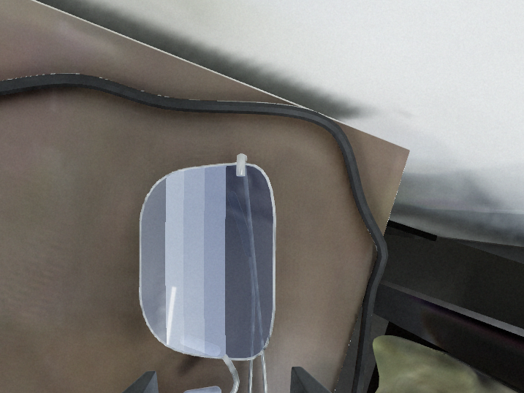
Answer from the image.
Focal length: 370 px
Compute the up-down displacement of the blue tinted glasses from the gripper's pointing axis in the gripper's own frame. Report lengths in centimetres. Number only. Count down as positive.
-2.1

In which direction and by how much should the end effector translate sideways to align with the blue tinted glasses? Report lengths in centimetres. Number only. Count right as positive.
-1.2

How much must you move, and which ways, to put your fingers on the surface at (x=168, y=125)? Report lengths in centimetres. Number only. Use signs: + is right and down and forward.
(-1.7, -7.3, 3.6)

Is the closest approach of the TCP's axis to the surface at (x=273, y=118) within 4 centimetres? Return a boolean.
False

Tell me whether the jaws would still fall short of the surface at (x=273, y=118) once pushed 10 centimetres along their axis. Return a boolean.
False

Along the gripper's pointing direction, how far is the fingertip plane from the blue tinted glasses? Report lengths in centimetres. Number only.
1.1

